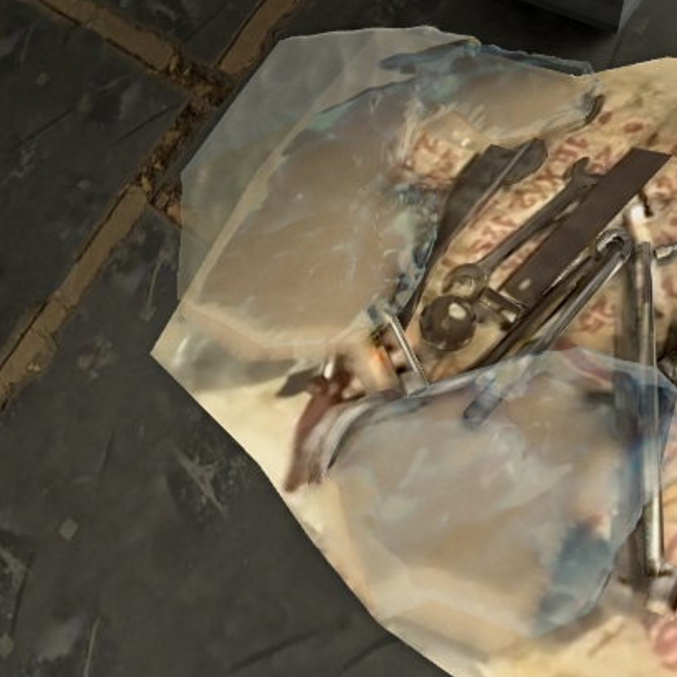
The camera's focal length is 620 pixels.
Q1. From this vantage point, how far off is the clear plastic bag at (441, 507)?
A1. 41.9 cm

Q2. I'd like the distance from the camera to the dark round disc at (456, 333).
A2. 48.1 cm

Q3. Which has the larger depth value, the dark brown metal strip at (624, 171) or pixel (611, 608)?
A3. The dark brown metal strip at (624, 171)

